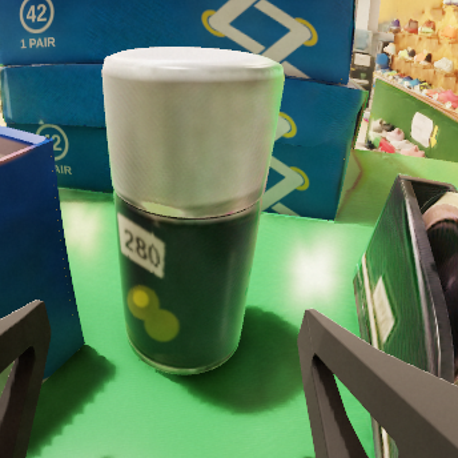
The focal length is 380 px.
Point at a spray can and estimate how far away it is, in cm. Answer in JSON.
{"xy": [197, 293], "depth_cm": 15.3}
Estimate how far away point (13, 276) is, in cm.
13.7
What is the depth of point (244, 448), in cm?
14.5
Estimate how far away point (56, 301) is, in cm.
16.4
